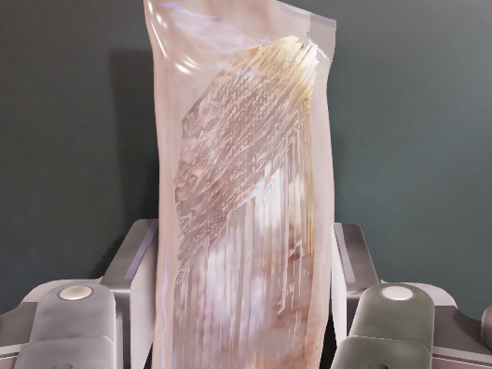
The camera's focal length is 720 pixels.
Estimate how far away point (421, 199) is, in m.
0.185
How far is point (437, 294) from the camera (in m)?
0.127
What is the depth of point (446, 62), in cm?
17.9
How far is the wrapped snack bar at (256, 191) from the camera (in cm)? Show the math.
Actual size ≈ 3.7 cm
Edge pixels: (159, 191), (334, 191)
Size in pixels = 334 − 159 = 175 px
Depth = focal length × actual size ÷ size in pixels = 720 × 3.7 ÷ 175 = 15.2 cm
